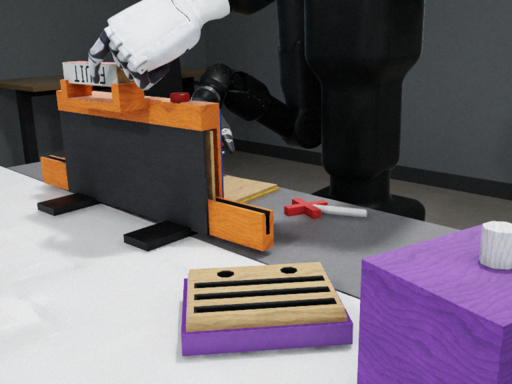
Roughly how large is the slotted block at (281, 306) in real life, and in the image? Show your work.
True size ~ 13.4 cm
Edge pixels: (182, 313), (341, 302)
Apparent size = sqrt((341 - 182)**2 + (313 - 302)**2) = 159 px
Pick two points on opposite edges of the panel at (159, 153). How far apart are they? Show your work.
True size ~ 18.7 cm
Edge pixels: (153, 249), (164, 98)
Apparent size = sqrt((164 - 153)**2 + (249 - 98)**2) = 151 px
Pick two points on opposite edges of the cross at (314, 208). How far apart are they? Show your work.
True size ~ 11.6 cm
Edge pixels: (284, 206), (367, 213)
Apparent size = sqrt((367 - 284)**2 + (213 - 206)**2) = 83 px
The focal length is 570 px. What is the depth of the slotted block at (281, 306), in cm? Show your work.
Distance from the camera = focal length * true size / apparent size = 570 * 13.4 / 159 = 48.0 cm
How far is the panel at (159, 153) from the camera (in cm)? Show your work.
Distance from the camera = focal length * true size / apparent size = 570 * 18.7 / 151 = 70.6 cm
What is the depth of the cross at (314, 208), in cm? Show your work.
Distance from the camera = focal length * true size / apparent size = 570 * 11.6 / 83 = 79.7 cm
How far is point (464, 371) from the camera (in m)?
0.32
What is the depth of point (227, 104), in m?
1.13
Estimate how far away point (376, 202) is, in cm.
114.2
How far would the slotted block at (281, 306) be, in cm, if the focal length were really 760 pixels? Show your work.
Distance from the camera = focal length * true size / apparent size = 760 * 13.4 / 159 = 64.1 cm
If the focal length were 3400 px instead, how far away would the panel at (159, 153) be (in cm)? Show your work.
Distance from the camera = focal length * true size / apparent size = 3400 * 18.7 / 151 = 421.1 cm
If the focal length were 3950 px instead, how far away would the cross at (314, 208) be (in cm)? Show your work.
Distance from the camera = focal length * true size / apparent size = 3950 * 11.6 / 83 = 552.0 cm
